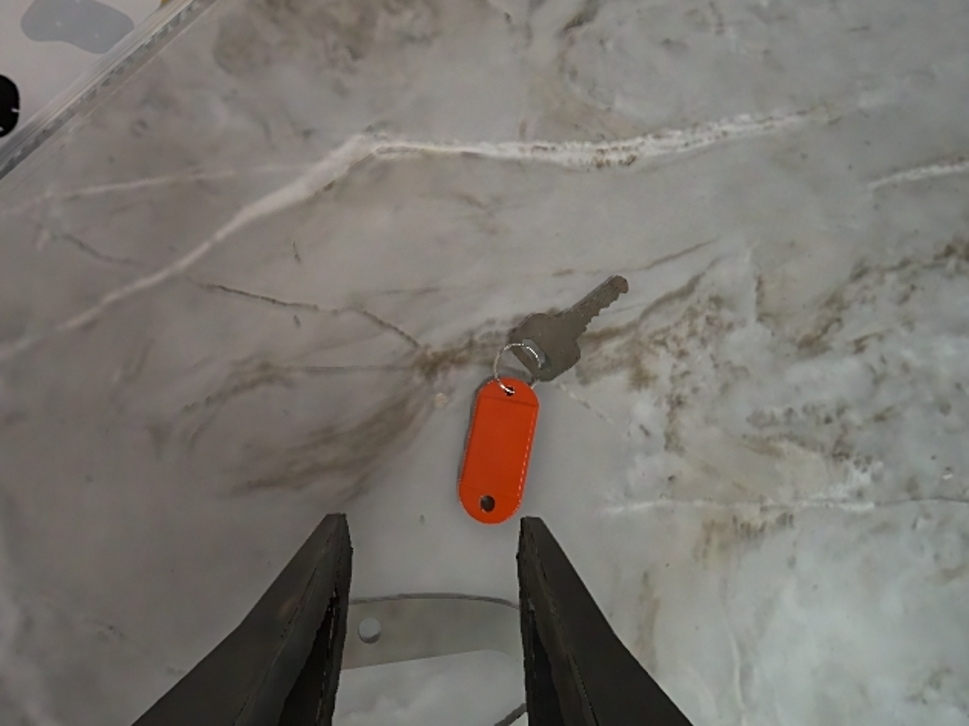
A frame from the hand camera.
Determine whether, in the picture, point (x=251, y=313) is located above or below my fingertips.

Above.

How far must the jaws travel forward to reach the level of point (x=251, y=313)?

Approx. 9.8 cm.

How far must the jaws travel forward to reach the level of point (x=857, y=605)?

Approx. 2.1 cm.

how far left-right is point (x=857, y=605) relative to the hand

13.2 cm to the right.

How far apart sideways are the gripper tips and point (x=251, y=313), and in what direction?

7.7 cm to the left.

